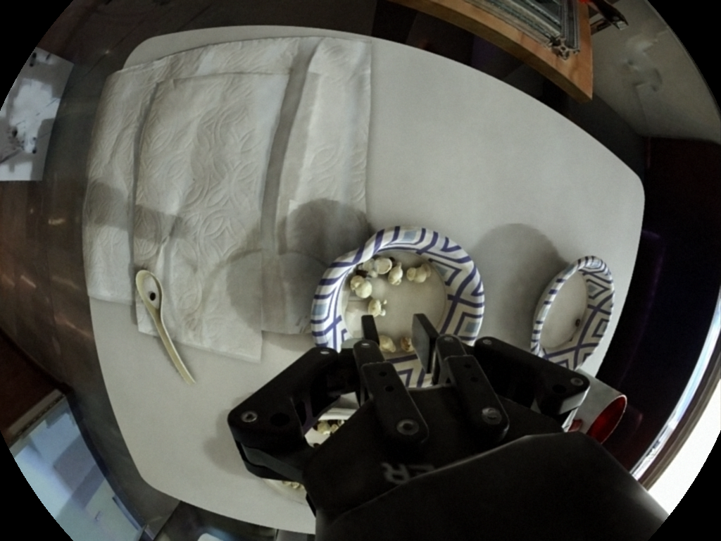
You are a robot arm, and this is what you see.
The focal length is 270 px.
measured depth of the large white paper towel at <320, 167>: 22.0cm
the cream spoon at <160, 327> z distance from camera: 23.1cm
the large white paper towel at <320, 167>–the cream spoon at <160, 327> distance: 23.3cm
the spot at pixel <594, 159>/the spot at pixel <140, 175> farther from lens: the spot at pixel <594, 159>
